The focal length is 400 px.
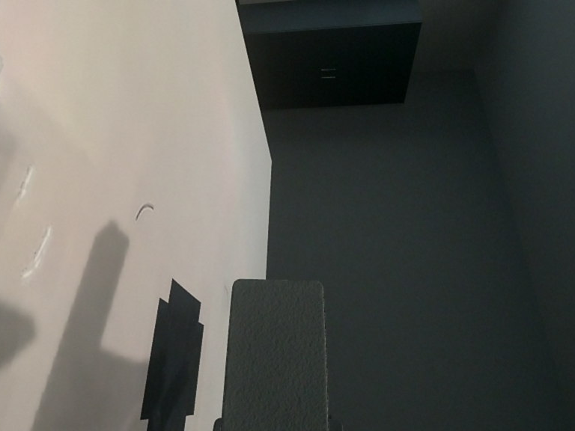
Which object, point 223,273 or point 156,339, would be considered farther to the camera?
point 223,273

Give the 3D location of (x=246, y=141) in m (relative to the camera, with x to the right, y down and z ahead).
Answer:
(-0.085, -0.151, 0.811)

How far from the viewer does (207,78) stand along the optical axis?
0.542 m

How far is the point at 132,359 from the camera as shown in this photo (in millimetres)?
318

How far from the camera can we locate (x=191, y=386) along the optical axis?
45.4 centimetres

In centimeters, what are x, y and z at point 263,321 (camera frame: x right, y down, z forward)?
(-1.3, 5.6, 21.2)

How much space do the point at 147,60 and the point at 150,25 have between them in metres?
0.035

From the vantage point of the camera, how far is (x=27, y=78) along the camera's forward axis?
21.1 cm

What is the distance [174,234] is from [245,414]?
25.6 cm

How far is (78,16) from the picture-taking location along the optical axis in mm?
257

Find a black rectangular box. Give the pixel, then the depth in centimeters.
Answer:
[294,342], 20.5 centimeters

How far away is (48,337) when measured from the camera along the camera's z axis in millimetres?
223

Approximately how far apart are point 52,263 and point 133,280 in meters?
0.100

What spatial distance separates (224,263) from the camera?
61.3 cm

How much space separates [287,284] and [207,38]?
446 mm

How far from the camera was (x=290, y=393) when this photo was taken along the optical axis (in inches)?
7.57

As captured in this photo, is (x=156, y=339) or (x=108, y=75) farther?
(x=156, y=339)

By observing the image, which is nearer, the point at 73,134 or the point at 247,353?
the point at 247,353
